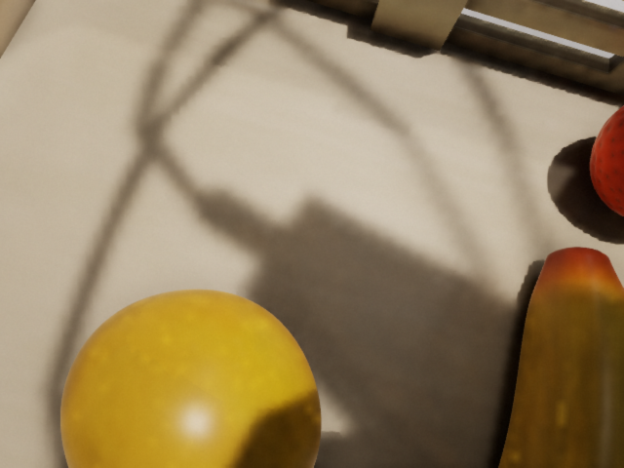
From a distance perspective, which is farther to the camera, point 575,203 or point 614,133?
point 575,203

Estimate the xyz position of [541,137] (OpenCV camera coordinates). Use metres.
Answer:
(0.092, -0.039, 0.166)

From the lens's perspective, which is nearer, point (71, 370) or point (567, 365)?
point (71, 370)

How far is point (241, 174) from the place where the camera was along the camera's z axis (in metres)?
0.148

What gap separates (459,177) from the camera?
0.157 m

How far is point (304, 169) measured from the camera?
15.1 cm

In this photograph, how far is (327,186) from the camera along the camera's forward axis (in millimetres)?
150

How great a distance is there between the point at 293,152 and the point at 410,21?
7.1cm

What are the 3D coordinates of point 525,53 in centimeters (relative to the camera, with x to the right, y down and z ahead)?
(8.7, -7.4, 16.9)

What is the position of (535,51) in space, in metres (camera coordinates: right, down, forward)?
(0.091, -0.074, 0.168)

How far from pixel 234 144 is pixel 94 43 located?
68mm

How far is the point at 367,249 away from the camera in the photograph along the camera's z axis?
0.145m

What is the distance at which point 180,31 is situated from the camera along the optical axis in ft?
0.533

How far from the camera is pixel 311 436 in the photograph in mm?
91

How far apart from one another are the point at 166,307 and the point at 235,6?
13.4 centimetres

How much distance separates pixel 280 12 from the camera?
17.0 cm

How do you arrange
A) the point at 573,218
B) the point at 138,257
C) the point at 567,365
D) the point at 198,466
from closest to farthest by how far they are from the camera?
the point at 198,466 → the point at 567,365 → the point at 138,257 → the point at 573,218

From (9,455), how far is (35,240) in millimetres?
64

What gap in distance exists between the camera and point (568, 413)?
11.0 cm

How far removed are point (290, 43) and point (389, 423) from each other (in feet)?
0.476

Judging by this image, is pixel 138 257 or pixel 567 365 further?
pixel 138 257

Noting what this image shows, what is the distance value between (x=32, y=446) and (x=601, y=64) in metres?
0.243

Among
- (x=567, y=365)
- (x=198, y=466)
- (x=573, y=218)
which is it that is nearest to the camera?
(x=198, y=466)
